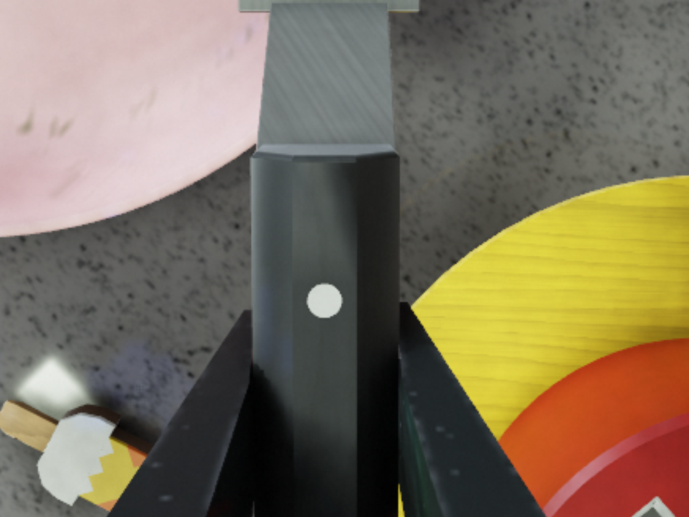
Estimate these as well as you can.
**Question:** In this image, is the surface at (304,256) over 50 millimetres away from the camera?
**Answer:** Yep.

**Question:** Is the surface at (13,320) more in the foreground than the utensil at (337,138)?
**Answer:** Nope.

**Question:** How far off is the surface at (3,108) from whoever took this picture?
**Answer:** Approximately 237 millimetres.

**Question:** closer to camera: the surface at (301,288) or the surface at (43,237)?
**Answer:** The surface at (301,288) is closer.

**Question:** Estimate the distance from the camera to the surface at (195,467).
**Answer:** 97 millimetres.

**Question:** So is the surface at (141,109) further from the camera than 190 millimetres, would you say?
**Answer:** Yep.

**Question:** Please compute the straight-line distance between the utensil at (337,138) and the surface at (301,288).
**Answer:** They're about 21 millimetres apart.

